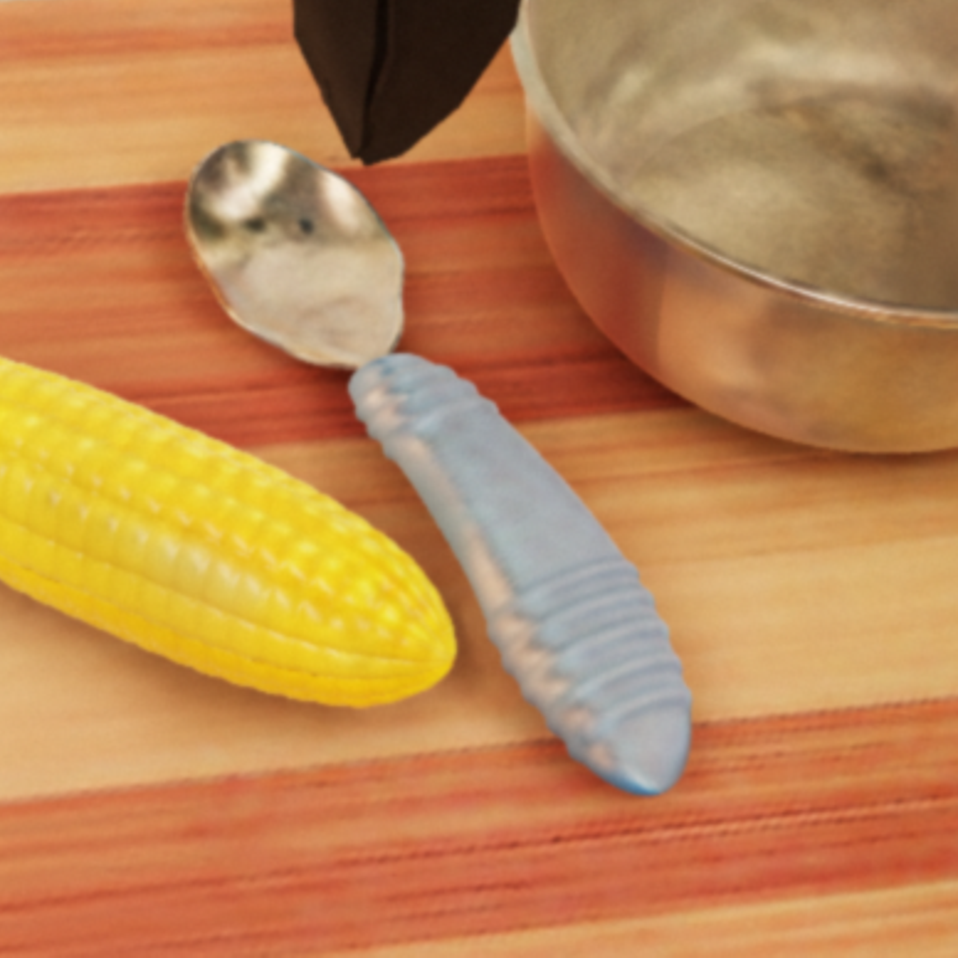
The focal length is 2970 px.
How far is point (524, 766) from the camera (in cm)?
41.4
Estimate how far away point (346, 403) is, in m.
0.457
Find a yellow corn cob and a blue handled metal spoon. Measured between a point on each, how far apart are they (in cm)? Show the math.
Yellow corn cob: at (198, 534), depth ≈ 39.8 cm
Blue handled metal spoon: at (541, 566), depth ≈ 41.7 cm
Gap across the image ≈ 4.7 cm
Depth gap = 41.7 - 39.8 = 1.9 cm
Total distance = sqrt(gap across the image^2 + depth gap^2) = sqrt(4.7^2 + 1.9^2) = 5.1 cm
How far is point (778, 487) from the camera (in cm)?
45.2
